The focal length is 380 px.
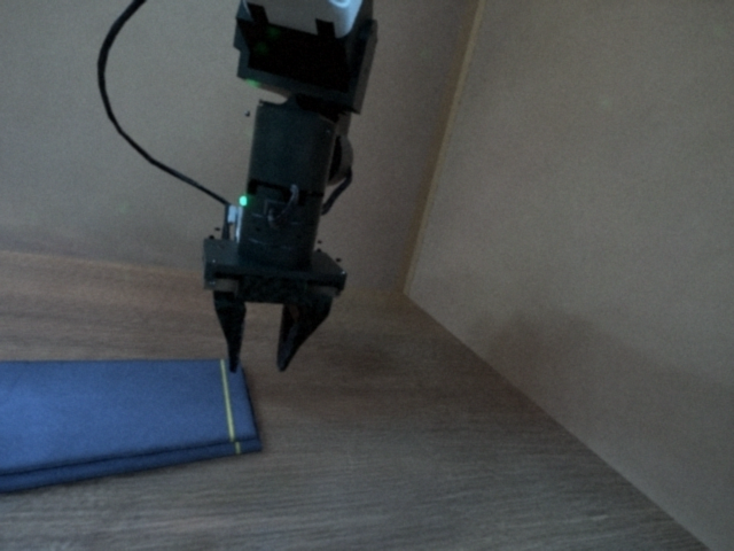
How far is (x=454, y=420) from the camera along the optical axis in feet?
1.176

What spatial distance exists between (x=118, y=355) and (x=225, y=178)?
1.015 ft

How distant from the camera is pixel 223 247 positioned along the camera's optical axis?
0.253 metres

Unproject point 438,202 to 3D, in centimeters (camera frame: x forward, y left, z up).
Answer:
(65.5, -12.2, 12.4)

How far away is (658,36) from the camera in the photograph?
348 mm

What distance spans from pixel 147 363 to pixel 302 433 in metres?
0.145

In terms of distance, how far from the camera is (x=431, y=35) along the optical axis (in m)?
0.601

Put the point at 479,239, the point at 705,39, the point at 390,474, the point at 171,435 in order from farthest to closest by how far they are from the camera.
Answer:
the point at 479,239
the point at 705,39
the point at 390,474
the point at 171,435

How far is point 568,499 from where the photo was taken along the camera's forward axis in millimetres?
291

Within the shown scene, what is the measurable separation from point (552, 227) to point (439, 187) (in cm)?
25.8

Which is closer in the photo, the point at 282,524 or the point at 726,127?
the point at 282,524

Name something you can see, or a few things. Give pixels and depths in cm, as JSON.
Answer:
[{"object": "denim trousers", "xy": [100, 398], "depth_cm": 26.9}]

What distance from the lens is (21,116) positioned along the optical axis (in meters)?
0.463

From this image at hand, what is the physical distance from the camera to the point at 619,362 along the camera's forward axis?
0.348m

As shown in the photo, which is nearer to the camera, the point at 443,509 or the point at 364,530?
the point at 364,530

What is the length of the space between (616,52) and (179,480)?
0.525 m

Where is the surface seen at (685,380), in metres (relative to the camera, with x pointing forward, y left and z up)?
(0.300, -0.249, -0.082)

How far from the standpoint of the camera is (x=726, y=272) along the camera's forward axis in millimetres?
284
